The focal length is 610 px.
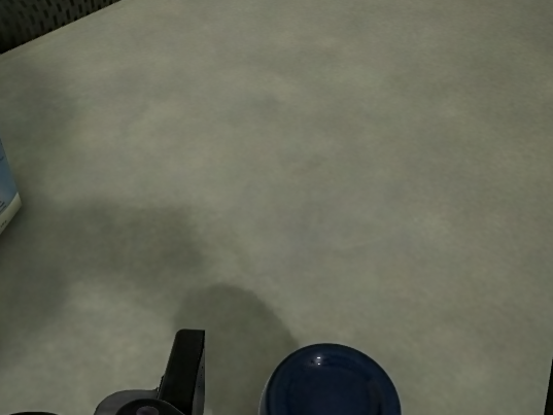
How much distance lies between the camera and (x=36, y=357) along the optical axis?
0.321m

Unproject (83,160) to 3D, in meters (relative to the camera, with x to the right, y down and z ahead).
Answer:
(-0.137, -0.034, 0.429)

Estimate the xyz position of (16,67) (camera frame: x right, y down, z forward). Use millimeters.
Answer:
(-218, -118, 503)

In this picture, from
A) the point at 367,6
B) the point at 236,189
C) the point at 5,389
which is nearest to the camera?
the point at 5,389

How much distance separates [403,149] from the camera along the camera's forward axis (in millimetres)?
458

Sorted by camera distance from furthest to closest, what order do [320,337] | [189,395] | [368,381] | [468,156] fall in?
[468,156], [320,337], [368,381], [189,395]

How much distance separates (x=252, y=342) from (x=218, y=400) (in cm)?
3.8

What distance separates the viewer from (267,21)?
57.6cm

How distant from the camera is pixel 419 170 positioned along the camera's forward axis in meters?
0.443

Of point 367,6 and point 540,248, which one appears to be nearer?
point 540,248

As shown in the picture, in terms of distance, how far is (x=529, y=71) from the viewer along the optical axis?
540 millimetres

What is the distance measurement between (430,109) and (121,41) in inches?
10.80

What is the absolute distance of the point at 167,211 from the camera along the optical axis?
1.312 ft

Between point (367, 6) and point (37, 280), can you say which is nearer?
point (37, 280)

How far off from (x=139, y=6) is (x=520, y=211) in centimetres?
39.1

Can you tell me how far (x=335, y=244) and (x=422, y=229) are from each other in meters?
0.060

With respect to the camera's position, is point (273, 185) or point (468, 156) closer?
point (273, 185)

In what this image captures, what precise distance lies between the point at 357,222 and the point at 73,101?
0.800 feet

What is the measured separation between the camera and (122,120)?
0.462 m

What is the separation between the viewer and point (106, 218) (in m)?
0.392

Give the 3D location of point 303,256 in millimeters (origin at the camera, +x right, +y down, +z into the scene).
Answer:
(16, 31, 381)

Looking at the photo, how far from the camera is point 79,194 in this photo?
40.6 centimetres

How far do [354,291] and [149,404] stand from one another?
0.265 m
